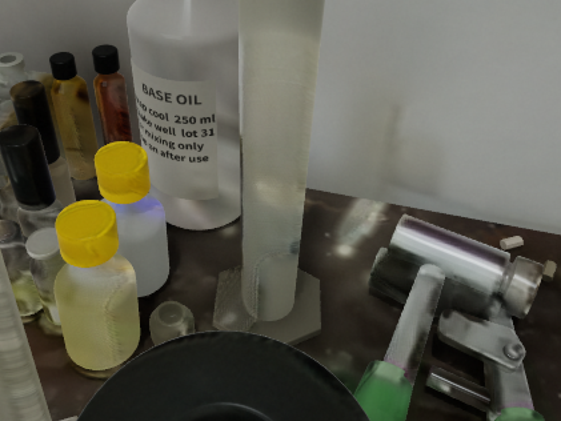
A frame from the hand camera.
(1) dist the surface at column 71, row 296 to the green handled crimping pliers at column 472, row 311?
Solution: roughly 15.7 cm
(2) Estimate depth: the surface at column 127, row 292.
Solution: roughly 21.0 cm
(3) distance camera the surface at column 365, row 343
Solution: roughly 25.0 cm
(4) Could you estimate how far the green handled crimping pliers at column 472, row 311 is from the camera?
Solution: roughly 24.3 cm
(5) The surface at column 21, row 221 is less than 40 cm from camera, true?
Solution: yep
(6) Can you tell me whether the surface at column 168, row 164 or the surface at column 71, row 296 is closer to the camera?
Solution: the surface at column 71, row 296
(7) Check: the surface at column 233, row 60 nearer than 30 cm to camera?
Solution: yep
